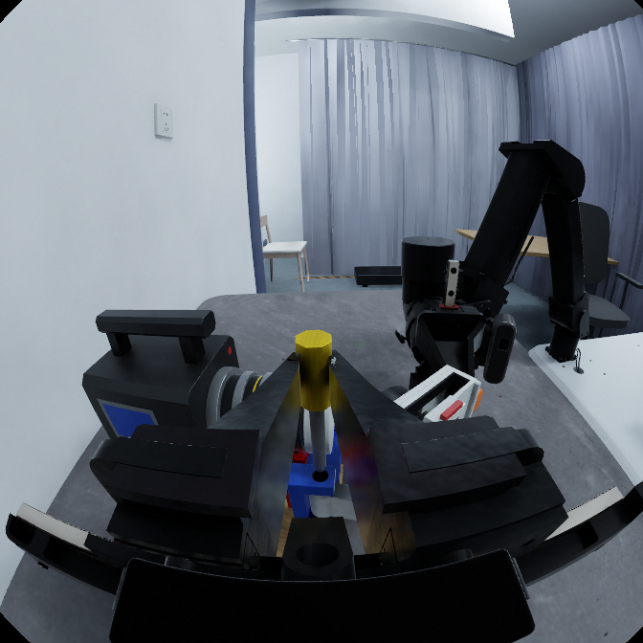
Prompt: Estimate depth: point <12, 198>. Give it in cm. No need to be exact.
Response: It's roughly 22 cm from the lens.

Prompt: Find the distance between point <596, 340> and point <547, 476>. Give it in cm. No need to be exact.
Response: Close to 78 cm.

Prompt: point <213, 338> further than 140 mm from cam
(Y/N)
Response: Y.

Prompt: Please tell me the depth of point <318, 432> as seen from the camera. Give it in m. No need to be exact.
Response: The camera is 0.13 m from point <318, 432>.

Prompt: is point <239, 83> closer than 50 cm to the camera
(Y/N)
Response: N.

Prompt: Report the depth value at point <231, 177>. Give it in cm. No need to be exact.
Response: Maybe 113 cm.

